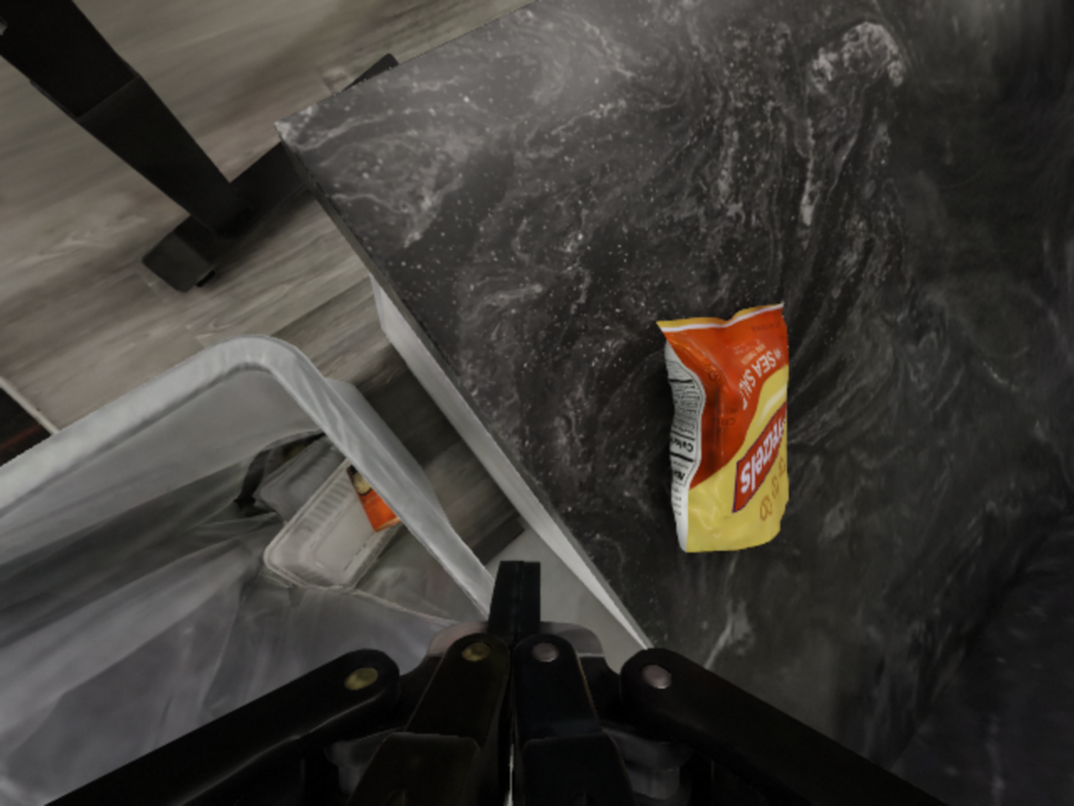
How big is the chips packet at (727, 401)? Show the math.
Actual span: about 12.7 cm
Opposite edges: (721, 319), (740, 548)
Apparent span = sqrt((740 - 721)^2 + (548 - 319)^2) = 230 px
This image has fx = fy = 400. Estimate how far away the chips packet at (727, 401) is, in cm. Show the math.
Depth = focal length * actual span / apparent span = 400 * 12.7 / 230 = 22.1 cm
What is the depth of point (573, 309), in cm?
21.2
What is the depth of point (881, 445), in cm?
30.7
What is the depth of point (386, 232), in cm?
17.9
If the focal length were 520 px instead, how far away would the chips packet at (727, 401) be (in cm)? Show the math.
Depth = focal length * actual span / apparent span = 520 * 12.7 / 230 = 28.7 cm
